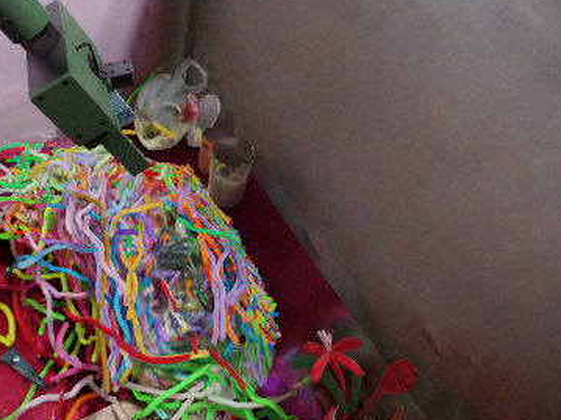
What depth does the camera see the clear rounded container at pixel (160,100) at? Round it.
88 centimetres
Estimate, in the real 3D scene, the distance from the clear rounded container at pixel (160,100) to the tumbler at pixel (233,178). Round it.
20 centimetres
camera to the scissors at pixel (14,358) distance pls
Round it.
66 centimetres
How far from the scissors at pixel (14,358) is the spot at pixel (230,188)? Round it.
39 centimetres
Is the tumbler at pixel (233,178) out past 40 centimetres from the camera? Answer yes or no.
yes
